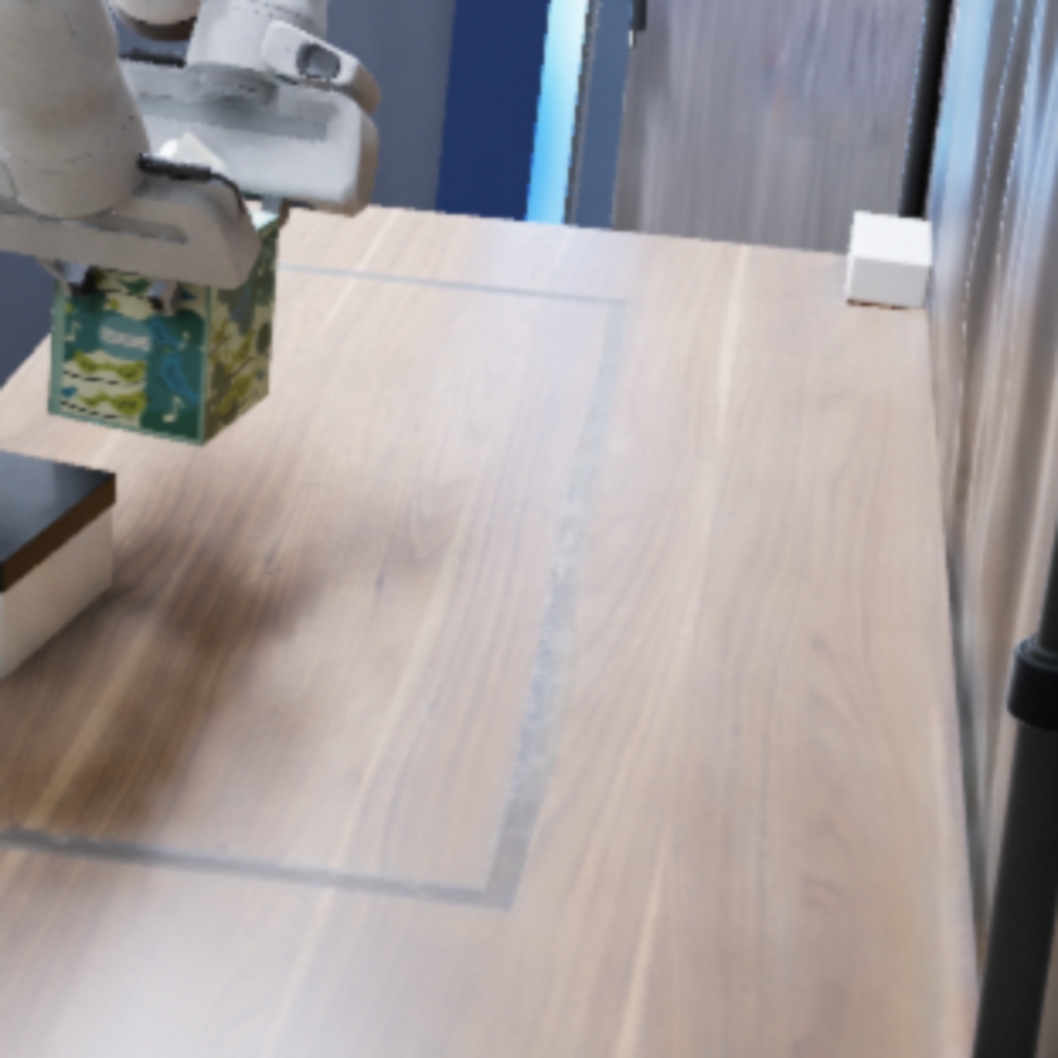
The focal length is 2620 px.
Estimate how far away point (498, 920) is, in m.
1.394
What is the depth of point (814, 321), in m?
2.339
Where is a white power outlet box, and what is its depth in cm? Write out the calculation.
Pixel: (882, 260)
Endpoints: (847, 257), (931, 267)
Apparent size = sqrt((931 - 847)^2 + (267 - 257)^2) = 85 px
True size ≈ 7.5 cm
Distance from the camera = focal length * true size / apparent size = 2620 * 7.5 / 85 = 231.2 cm
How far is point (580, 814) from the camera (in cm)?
150.3
